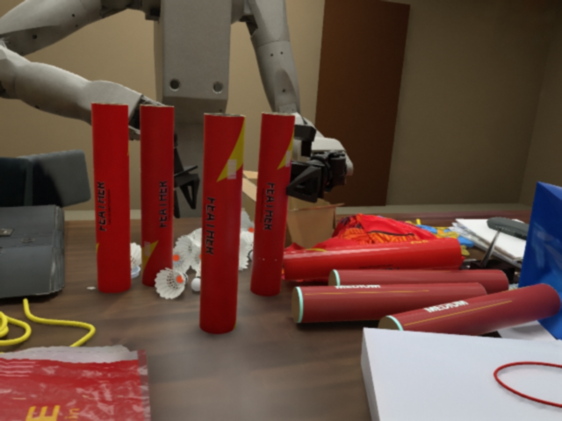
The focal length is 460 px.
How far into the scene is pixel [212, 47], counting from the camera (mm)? I'd estimate 1273 mm.
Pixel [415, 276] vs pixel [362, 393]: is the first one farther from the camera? Yep.
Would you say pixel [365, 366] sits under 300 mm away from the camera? Nope.
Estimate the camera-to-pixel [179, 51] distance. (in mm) Estimated at 1249 mm.
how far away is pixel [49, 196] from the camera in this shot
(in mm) Pixel [49, 196] sits about 1741 mm away.
